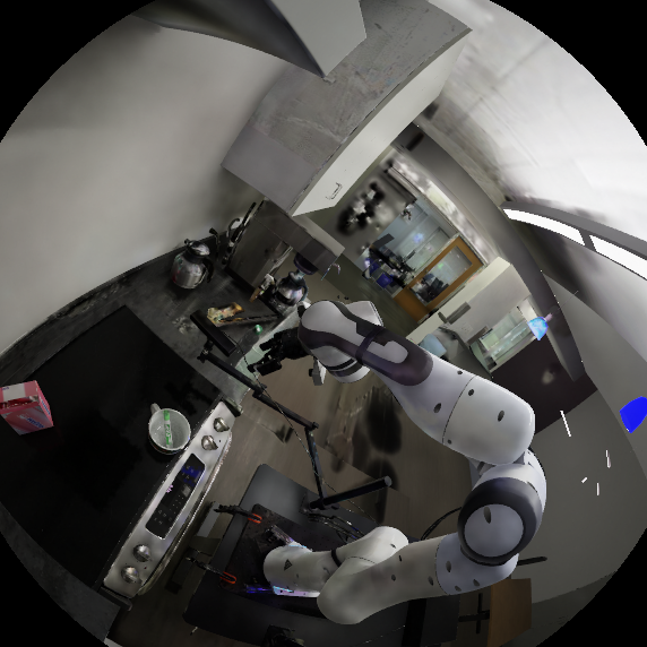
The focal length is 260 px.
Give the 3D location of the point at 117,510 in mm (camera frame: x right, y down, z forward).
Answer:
(-528, 466, 381)

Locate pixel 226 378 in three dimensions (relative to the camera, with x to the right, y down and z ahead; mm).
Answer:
(-365, 204, 914)

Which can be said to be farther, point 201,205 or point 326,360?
point 201,205

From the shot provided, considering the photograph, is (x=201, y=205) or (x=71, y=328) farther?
(x=201, y=205)

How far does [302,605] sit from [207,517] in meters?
0.931

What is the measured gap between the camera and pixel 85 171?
340 millimetres

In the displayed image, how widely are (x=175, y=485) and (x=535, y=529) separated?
0.809 m

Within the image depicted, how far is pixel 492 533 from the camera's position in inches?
6.15

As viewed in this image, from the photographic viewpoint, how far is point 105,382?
58.0 cm

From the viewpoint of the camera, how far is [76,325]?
1.970 feet

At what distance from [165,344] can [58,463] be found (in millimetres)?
565

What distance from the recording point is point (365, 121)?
0.679 m

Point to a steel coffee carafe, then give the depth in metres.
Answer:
(186, 266), 0.994 metres

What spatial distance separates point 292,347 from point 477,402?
420 millimetres

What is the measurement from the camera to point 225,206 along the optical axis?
46.13 inches

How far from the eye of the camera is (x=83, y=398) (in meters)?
0.498

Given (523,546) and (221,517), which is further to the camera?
(221,517)

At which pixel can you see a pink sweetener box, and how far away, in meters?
(34, 395), 0.307 meters

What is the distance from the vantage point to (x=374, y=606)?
23.4 centimetres
